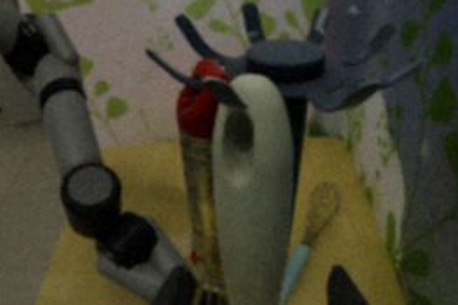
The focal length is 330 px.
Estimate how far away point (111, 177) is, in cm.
31.2
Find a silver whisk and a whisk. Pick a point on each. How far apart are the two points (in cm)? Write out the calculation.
Silver whisk: at (195, 151), depth ~ 11.0 cm
Whisk: at (255, 231), depth ~ 10.0 cm
Offset across the image ~ 3.3 cm
Depth offset = 11.0 - 10.0 = 1.0 cm
Total distance = sqrt(offset across the image**2 + depth offset**2) = sqrt(3.3**2 + 1.0**2) = 3.4 cm
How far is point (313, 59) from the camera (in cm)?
9.7
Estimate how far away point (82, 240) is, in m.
0.550
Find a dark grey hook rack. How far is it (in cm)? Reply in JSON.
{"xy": [313, 70], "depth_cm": 9.8}
